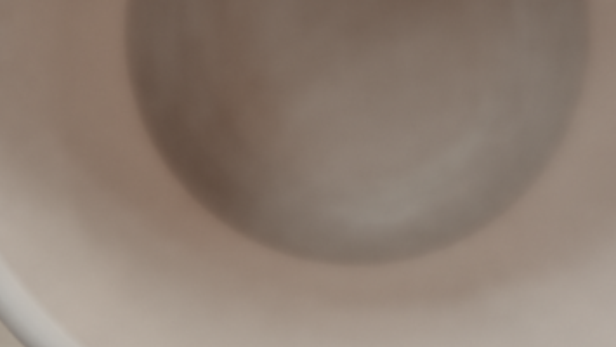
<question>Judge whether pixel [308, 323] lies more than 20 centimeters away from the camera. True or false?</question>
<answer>false</answer>
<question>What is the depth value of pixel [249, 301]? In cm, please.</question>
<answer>roughly 14.4 centimeters</answer>
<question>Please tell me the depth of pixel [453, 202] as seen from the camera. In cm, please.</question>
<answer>roughly 18.8 centimeters</answer>
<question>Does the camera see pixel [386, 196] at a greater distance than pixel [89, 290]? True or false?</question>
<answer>true</answer>
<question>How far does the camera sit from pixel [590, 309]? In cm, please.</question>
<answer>roughly 12.2 centimeters</answer>
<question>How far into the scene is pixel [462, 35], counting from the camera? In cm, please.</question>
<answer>roughly 19.0 centimeters</answer>
